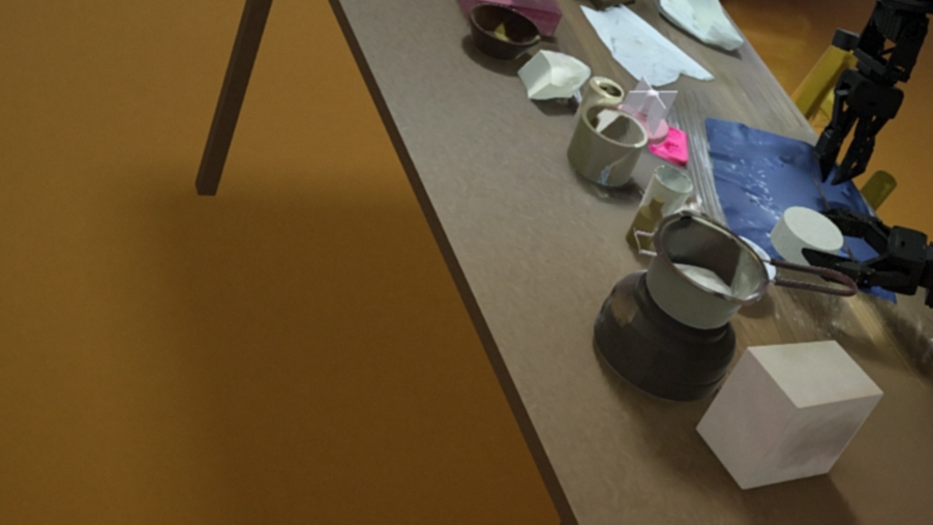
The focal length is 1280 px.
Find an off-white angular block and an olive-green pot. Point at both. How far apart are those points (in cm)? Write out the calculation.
Off-white angular block: pixel (564, 71), depth ≈ 187.8 cm
Olive-green pot: pixel (615, 139), depth ≈ 182.3 cm
Offset in the image plane ≈ 12.0 cm
Depth offset = 187.8 - 182.3 = 5.5 cm
Straight-line distance = √(offset in the image plane² + depth offset²) = √(12.0² + 5.5²) = 13.2 cm
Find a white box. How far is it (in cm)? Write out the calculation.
Pixel: (811, 388)
Edge pixels: (736, 481), (836, 341)
Apparent span = √((836 - 736)² + (481 - 341)²) = 172 px
Actual span ≈ 19.0 cm
Depth = focal length · actual span / apparent span = 1280 · 19.0 / 172 = 141.4 cm
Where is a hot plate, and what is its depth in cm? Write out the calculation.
Pixel: (673, 345)
Edge pixels: (602, 306), (723, 377)
Apparent span = √((723 - 602)² + (377 - 306)²) = 140 px
Actual span ≈ 15.6 cm
Depth = focal length · actual span / apparent span = 1280 · 15.6 / 140 = 142.6 cm
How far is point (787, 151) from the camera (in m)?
2.013
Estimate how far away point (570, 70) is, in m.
1.881
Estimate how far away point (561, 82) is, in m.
1.870
